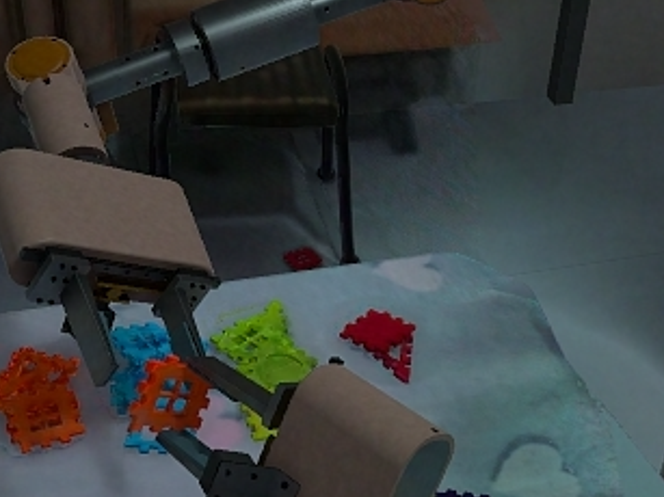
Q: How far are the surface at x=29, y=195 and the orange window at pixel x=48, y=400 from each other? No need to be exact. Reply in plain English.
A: About 21 cm apart.
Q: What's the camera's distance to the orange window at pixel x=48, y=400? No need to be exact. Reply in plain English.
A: 94 cm from the camera.
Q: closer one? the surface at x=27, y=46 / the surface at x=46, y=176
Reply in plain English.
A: Closer: the surface at x=46, y=176
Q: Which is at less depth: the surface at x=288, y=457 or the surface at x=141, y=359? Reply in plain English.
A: Pretty sure it's the surface at x=288, y=457.
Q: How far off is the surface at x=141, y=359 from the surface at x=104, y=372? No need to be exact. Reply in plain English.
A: Looks like 22 cm.
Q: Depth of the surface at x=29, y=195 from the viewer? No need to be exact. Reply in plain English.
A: It's about 79 cm away.
